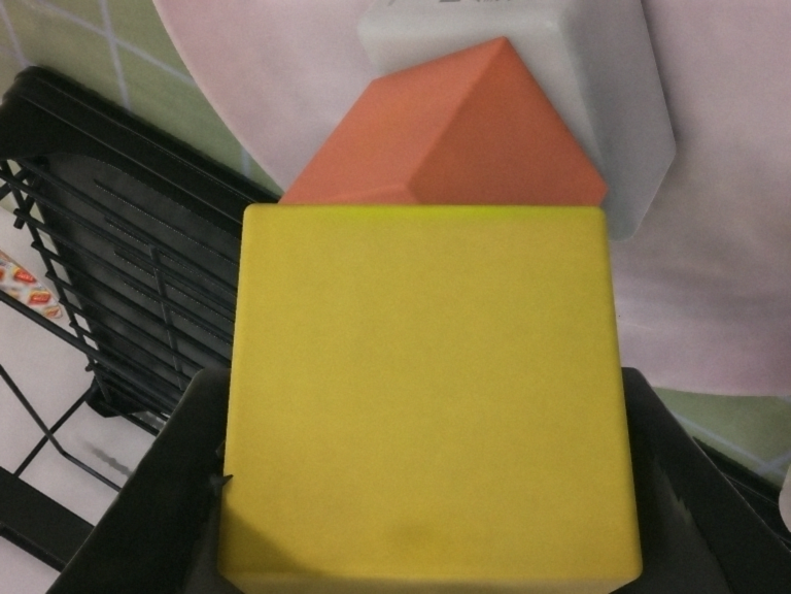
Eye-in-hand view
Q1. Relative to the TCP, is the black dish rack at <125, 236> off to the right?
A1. No

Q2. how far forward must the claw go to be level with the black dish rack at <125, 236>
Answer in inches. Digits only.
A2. 9.6

